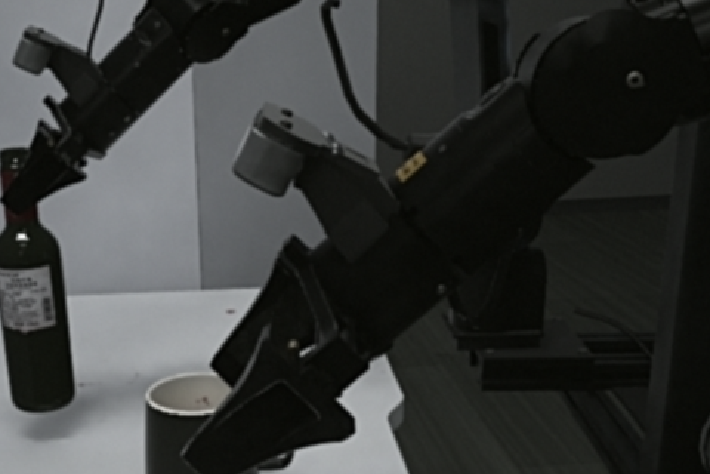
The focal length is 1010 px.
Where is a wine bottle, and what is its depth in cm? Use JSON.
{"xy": [33, 331], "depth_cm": 90.2}
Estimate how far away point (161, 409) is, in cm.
77.2
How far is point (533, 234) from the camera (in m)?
1.02
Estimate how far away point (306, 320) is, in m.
0.53
